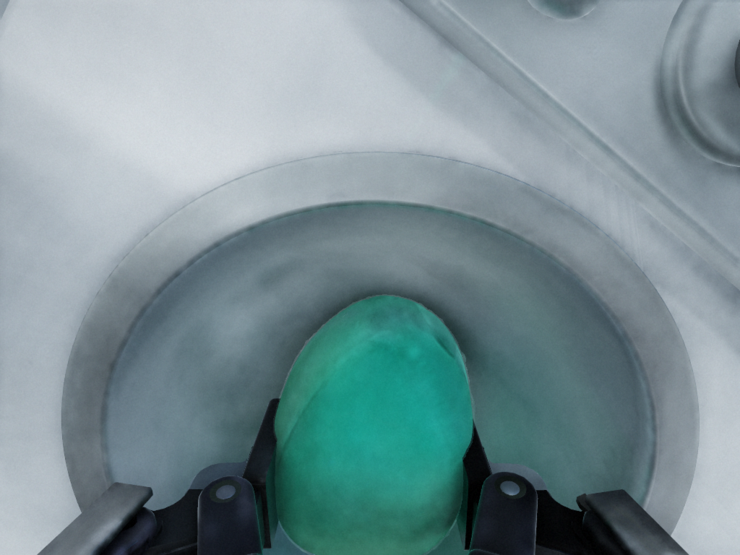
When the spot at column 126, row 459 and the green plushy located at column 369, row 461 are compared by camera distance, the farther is the spot at column 126, row 459.
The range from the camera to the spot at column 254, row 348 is 18.0cm.
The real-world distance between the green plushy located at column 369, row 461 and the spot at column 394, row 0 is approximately 9.9cm.
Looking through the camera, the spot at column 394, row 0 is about 10.0cm away.
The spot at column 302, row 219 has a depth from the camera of 13.6cm.
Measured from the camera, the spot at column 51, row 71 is 10.7cm away.
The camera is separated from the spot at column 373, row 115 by 10.7cm.
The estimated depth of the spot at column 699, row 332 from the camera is 12.0cm.
